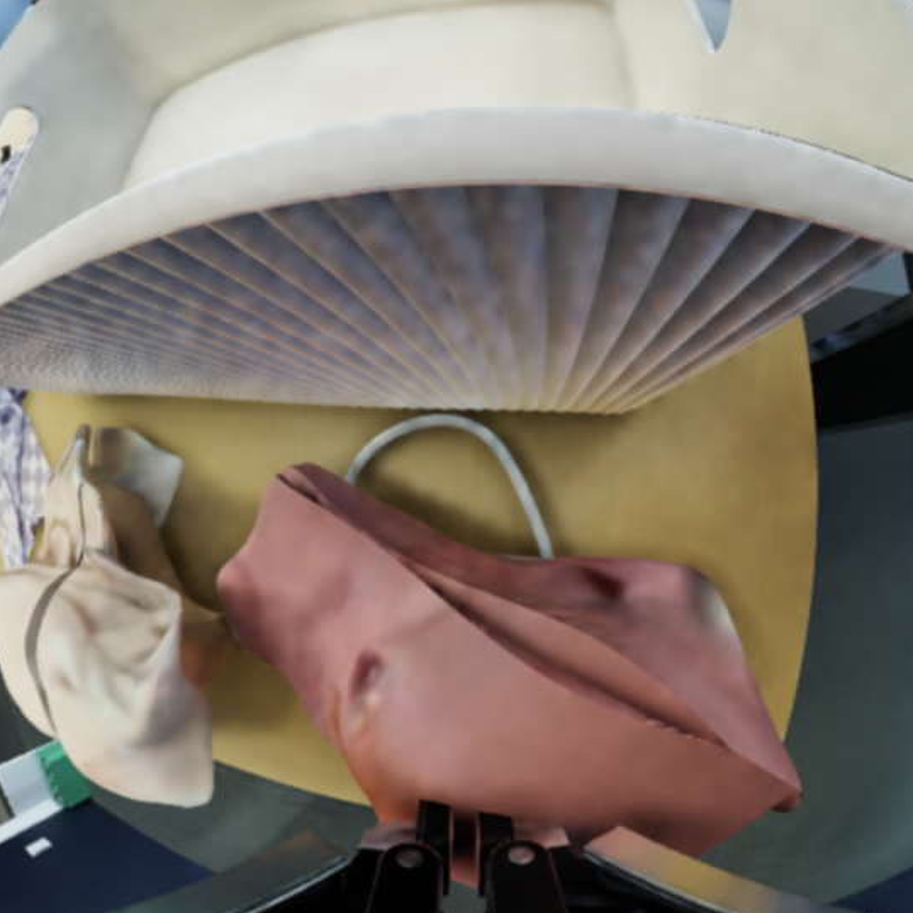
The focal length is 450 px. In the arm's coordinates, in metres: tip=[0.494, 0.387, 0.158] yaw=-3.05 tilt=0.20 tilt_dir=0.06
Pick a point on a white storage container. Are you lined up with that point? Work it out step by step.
White storage container: pixel (168, 126)
Spot straight below the gripper: (493, 676)
Offset right in the picture ~ -0.242 m
Offset up in the picture ~ 0.354 m
Picture right, in the arm's axes = (cos(yaw), sin(yaw)) = (cos(-3.05), sin(-3.05)) = (-0.996, -0.091)
Picture up, in the arm's axes = (-sin(yaw), cos(yaw)) = (0.091, -0.996)
Move = offset right * picture right + offset up * picture up = -0.242 * (-0.996, -0.091) + 0.354 * (0.091, -0.996) = (0.273, -0.331) m
New position = tip + move = (0.494, 0.387) + (0.273, -0.331) = (0.767, 0.056) m
Distance to move = sqrt(0.273**2 + (-0.331)**2) = 0.429 m
Lined up (within 0.02 m)? 0.429 >= 0.02, so no
